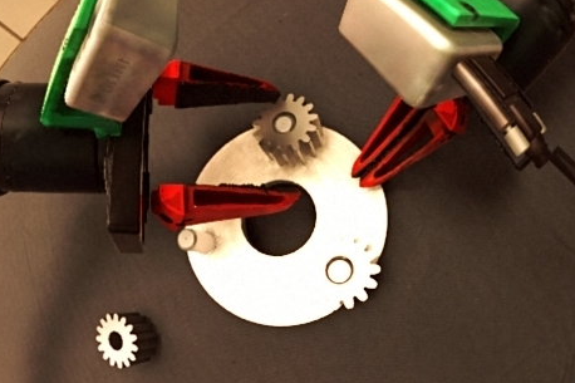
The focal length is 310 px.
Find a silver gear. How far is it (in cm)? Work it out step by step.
Position in the image: (284, 145)
Edge pixels: (258, 144), (318, 120)
Size in pixels = sqrt((318 - 258)**2 + (144 - 120)**2) = 65 px
Actual size ~ 4.0 cm
Depth = focal length * actual size / size in pixels = 310 * 4.0 / 65 = 19.1 cm
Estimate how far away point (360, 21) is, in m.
0.09
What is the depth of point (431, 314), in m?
0.15
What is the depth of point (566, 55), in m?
0.15
